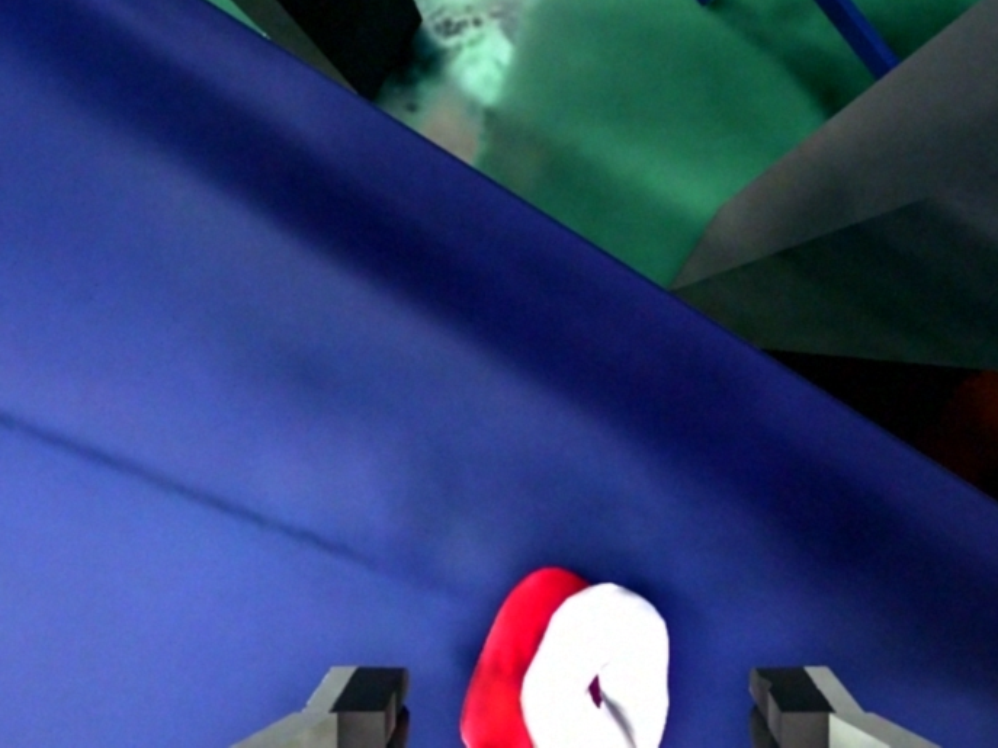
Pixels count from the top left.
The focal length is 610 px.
1. Compute the distance from the fingertips to the surface at (276,167).
approx. 13.5 cm
2. Tell me how to nudge the arm so it's aiming right at the surface at (979,594).
right 9.4 cm, up 1.3 cm
3. Work out how much the end effector should move sideways and vertically to point at the surface at (231,153).
left 8.1 cm, up 11.7 cm
